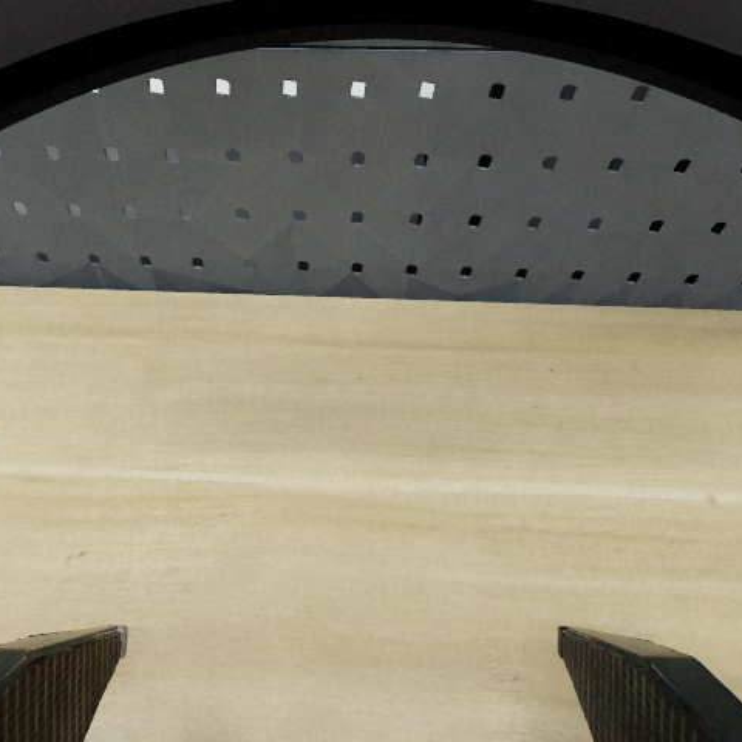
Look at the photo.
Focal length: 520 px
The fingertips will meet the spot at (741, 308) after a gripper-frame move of 18.3 centimetres right, 7.2 centimetres up and 14.6 centimetres forward.
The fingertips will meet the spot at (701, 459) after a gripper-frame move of 12.0 centimetres right, 1.7 centimetres up and 7.6 centimetres forward.
